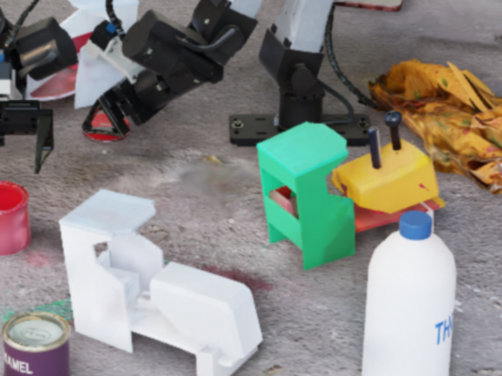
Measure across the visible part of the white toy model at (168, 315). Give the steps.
Physical size ≈ 27.5 cm
Edge pixels: (62, 217), (231, 373)
Apparent size = √((231 - 62)² + (373 - 217)²) = 230 px
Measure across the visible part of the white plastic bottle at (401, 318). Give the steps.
Physical size ≈ 10.1 cm
Edge pixels: (365, 316), (452, 321)
Apparent size = √((452 - 365)² + (321 - 316)²) = 87 px
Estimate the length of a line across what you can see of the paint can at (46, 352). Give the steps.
Physical size ≈ 7.9 cm
Edge pixels: (3, 353), (70, 352)
Apparent size = √((70 - 3)² + (353 - 352)²) = 67 px
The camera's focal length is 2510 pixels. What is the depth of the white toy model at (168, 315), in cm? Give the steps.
Depth = focal length · physical size / apparent size = 2510 · 27.5 / 230 = 300.1 cm
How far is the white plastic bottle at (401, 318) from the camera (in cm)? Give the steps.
Depth = focal length · physical size / apparent size = 2510 · 10.1 / 87 = 291.4 cm
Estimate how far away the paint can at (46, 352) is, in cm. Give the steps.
Depth = focal length · physical size / apparent size = 2510 · 7.9 / 67 = 296.0 cm
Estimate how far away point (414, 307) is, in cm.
288.1
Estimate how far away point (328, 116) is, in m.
3.554
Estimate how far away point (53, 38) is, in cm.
339.1
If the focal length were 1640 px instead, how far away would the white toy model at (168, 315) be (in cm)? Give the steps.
Depth = focal length · physical size / apparent size = 1640 · 27.5 / 230 = 196.1 cm
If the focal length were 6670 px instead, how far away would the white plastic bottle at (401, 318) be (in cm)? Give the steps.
Depth = focal length · physical size / apparent size = 6670 · 10.1 / 87 = 774.3 cm
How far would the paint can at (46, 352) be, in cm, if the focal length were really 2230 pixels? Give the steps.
Depth = focal length · physical size / apparent size = 2230 · 7.9 / 67 = 262.9 cm
